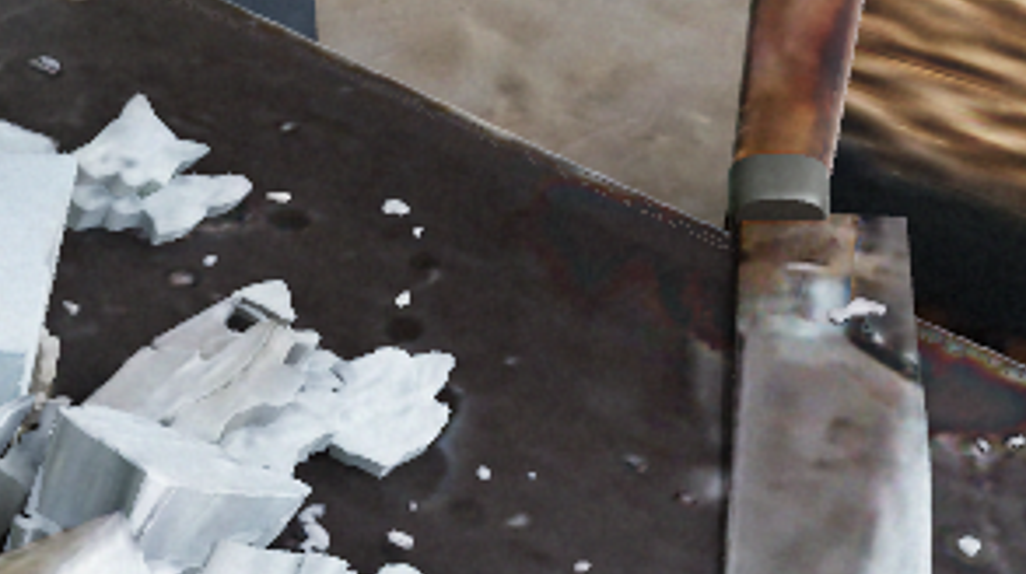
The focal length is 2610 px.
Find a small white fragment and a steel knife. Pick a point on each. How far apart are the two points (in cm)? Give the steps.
Small white fragment: pixel (194, 204), depth ~ 47.3 cm
Steel knife: pixel (824, 453), depth ~ 43.0 cm
Difference in the image plane ~ 11.8 cm
Depth difference = 47.3 - 43.0 = 4.3 cm
Distance = sqrt(difference in the image plane**2 + depth difference**2) = sqrt(11.8**2 + 4.3**2) = 12.6 cm
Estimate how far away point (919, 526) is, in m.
0.418
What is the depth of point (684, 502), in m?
0.424
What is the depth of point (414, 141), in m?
0.496
